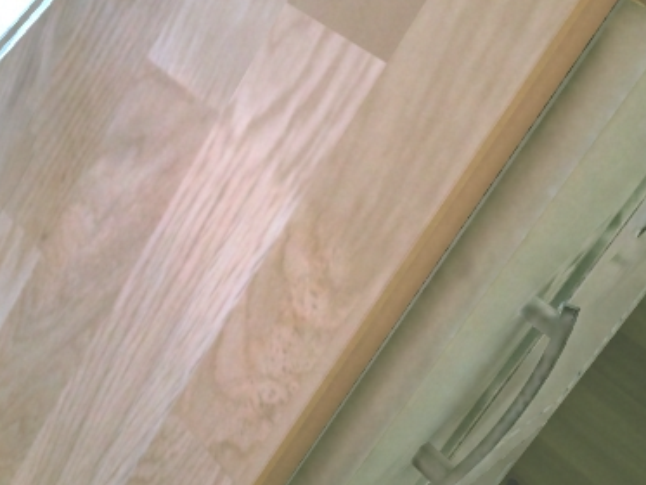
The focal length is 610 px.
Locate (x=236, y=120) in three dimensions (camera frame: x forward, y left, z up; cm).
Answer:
(22.8, 3.2, 4.6)

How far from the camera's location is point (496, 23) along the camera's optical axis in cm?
17.9

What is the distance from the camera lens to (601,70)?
0.615 ft

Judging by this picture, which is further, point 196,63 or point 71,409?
point 71,409

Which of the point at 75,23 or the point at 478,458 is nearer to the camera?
the point at 75,23

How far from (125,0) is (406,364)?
0.193m

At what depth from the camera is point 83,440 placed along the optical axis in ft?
0.841

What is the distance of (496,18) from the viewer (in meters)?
0.179

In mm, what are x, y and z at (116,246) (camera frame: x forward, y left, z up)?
(255, 84, -2)

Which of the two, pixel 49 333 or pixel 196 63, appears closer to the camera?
pixel 196 63

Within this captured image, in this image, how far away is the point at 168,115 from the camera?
0.246 meters

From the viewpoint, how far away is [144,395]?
9.49 inches

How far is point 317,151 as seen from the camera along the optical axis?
0.684ft

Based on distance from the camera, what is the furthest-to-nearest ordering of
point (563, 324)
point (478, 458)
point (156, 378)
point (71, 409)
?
point (478, 458), point (563, 324), point (71, 409), point (156, 378)

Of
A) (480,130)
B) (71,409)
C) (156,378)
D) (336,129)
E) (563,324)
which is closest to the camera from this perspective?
(480,130)

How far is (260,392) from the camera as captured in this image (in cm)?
21.4

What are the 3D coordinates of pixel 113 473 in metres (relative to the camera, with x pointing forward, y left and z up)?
(0.246, 0.081, -0.090)

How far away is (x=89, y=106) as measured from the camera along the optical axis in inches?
10.68

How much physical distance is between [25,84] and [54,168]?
5.1 centimetres

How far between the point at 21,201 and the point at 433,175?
0.203 metres

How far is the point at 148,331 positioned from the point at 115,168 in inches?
2.77

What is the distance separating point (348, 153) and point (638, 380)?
933 millimetres

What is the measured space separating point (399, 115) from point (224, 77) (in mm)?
77
